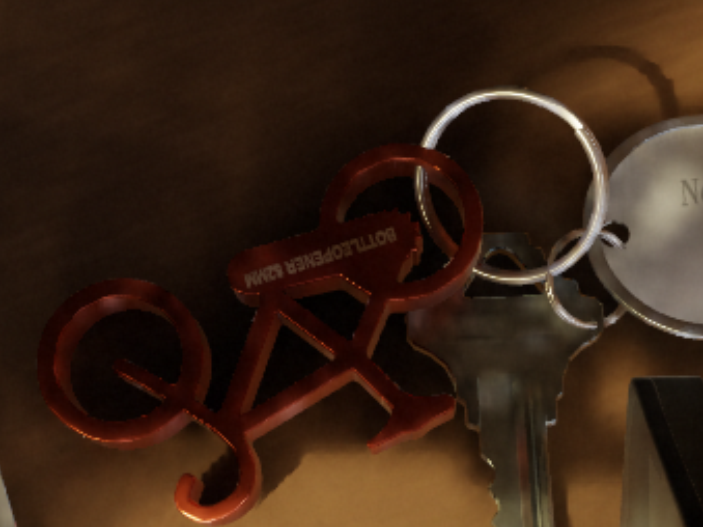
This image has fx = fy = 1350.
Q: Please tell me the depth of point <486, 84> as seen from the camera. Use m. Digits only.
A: 0.179
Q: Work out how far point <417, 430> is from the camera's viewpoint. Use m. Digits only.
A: 0.157
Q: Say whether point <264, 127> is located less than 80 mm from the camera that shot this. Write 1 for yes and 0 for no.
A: 0
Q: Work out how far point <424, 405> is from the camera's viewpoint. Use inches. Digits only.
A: 6.2
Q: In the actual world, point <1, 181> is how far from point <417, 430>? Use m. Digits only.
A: 0.064
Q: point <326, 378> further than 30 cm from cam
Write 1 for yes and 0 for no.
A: 0
